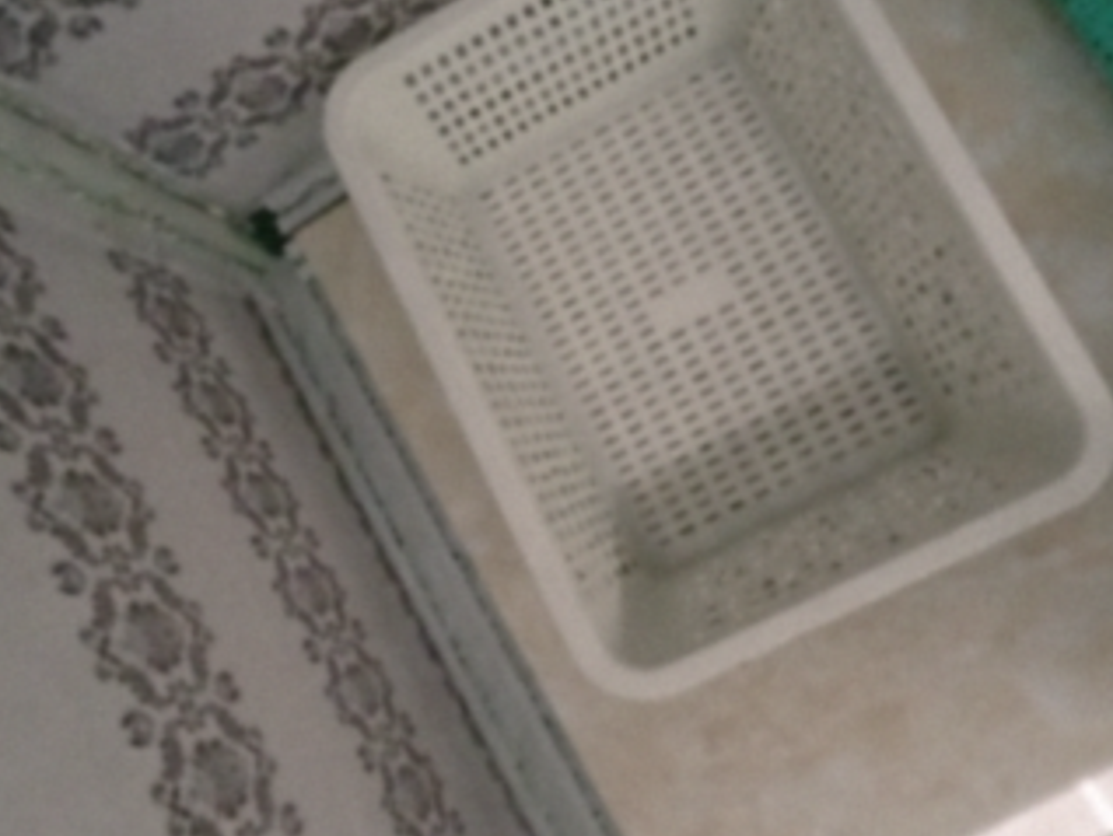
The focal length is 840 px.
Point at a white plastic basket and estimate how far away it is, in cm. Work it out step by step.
Location: (638, 620)
Endpoints: (448, 400), (961, 143)
Apparent size = sqrt((961 - 448)**2 + (400 - 143)**2) = 574 px
True size ~ 26.6 cm
Depth = focal length * true size / apparent size = 840 * 26.6 / 574 = 38.9 cm
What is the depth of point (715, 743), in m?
0.481
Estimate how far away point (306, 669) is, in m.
0.410
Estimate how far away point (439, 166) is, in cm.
49.8
